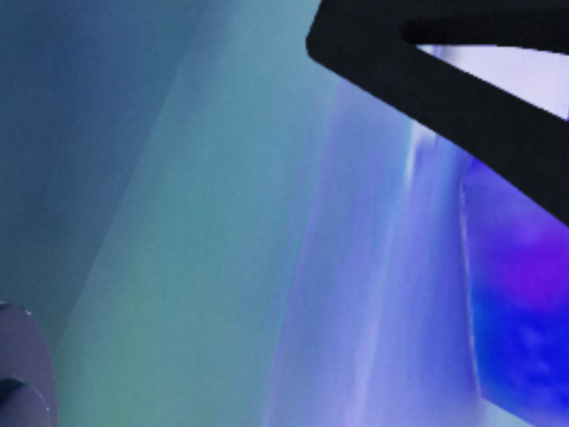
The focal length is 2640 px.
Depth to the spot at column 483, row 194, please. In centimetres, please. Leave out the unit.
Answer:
66.4
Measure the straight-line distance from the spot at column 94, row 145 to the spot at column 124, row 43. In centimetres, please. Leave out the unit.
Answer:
1.7
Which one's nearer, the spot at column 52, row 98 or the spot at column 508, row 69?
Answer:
spot at column 52, row 98
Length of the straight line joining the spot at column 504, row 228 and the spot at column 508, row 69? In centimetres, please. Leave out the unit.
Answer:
6.7
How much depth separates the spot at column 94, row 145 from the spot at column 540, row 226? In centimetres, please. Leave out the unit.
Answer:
28.5
